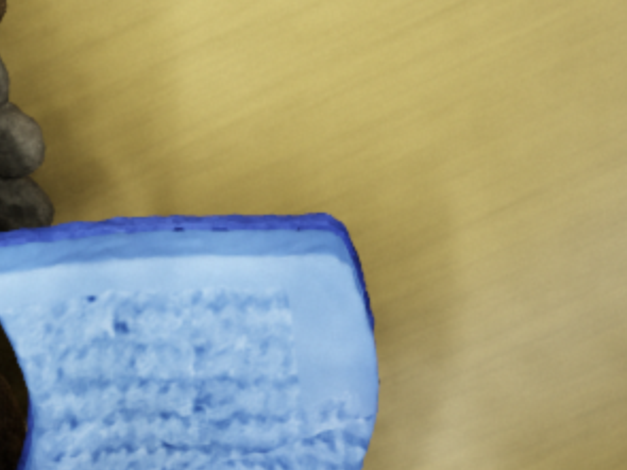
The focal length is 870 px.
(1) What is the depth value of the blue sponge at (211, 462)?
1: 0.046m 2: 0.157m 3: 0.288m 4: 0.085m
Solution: 2: 0.157m
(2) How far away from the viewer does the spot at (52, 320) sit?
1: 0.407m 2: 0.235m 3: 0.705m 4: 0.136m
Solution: 4: 0.136m
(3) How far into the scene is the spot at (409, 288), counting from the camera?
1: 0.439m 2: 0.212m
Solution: 2: 0.212m
